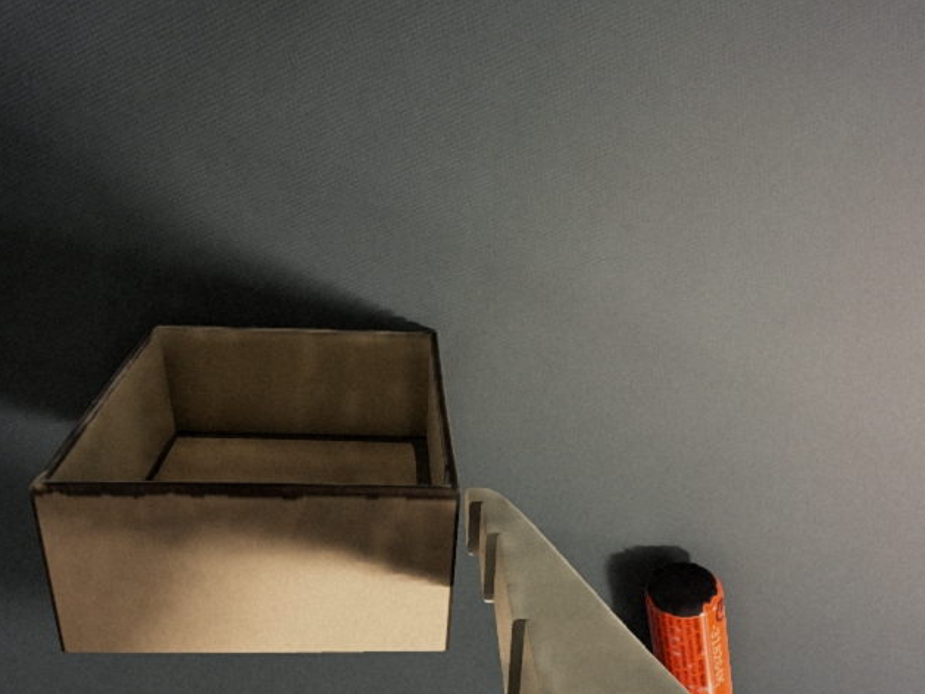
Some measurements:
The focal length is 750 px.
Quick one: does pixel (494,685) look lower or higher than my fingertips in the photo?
lower

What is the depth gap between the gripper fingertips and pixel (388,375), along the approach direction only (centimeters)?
4.2 cm

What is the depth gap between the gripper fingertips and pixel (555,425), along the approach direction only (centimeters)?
4.7 cm

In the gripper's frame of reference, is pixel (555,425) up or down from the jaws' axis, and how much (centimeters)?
1.3 cm down

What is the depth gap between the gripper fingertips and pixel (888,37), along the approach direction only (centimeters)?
4.7 cm

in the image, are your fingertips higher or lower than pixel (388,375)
lower

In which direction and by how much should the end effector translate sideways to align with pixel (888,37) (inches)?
4.0 in to the right

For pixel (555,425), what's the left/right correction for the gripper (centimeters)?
4.1 cm to the right

